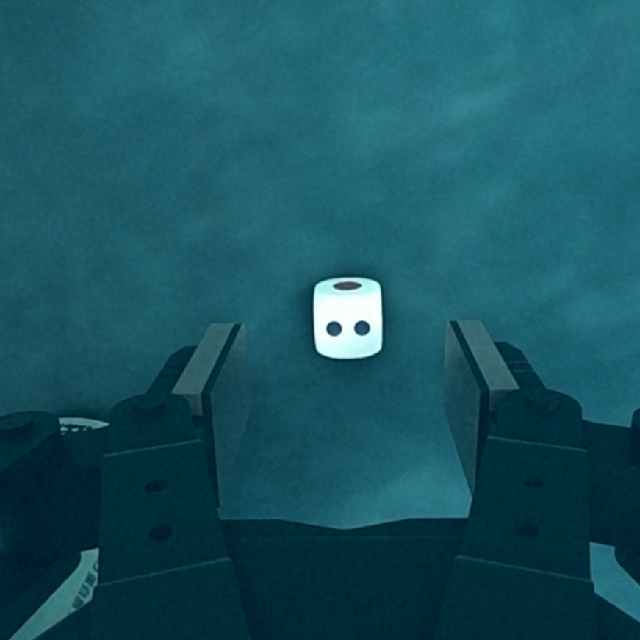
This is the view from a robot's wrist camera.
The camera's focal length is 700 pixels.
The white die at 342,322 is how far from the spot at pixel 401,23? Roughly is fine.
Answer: 3 inches
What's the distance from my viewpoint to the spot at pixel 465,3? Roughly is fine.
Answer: 7 inches
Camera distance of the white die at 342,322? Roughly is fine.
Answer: 7 inches
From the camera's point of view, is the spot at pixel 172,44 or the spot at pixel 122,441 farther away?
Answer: The spot at pixel 172,44
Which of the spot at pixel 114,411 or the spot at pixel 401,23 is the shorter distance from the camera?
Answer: The spot at pixel 114,411
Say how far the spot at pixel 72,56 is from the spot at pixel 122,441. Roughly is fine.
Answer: 5 inches
